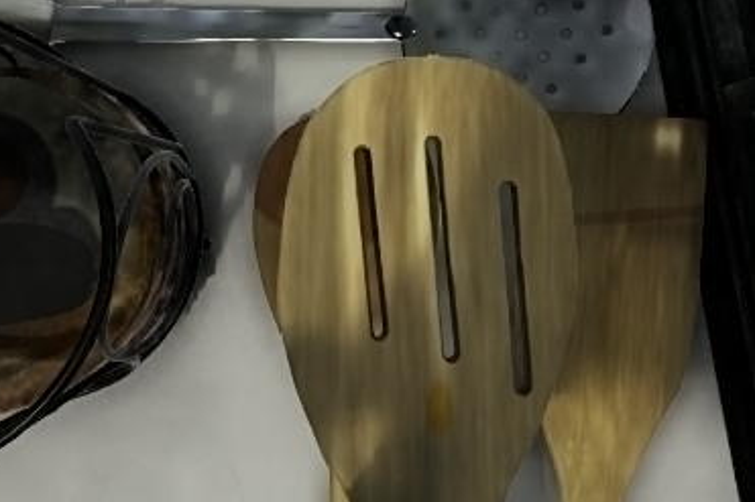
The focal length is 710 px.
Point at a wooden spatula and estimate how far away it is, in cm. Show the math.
Location: (414, 464)
Edges: (303, 407), (547, 407)
Size in pixels = 547 - 303 = 244 px
Physical size ~ 5.1 cm
Distance = focal length * physical size / size in pixels = 710 * 5.1 / 244 = 14.8 cm
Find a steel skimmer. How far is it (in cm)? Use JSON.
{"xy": [438, 9], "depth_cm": 24.8}
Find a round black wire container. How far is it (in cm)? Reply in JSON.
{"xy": [110, 244], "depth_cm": 16.5}
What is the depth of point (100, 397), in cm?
24.3
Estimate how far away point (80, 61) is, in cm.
25.5
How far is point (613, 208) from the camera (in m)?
0.23
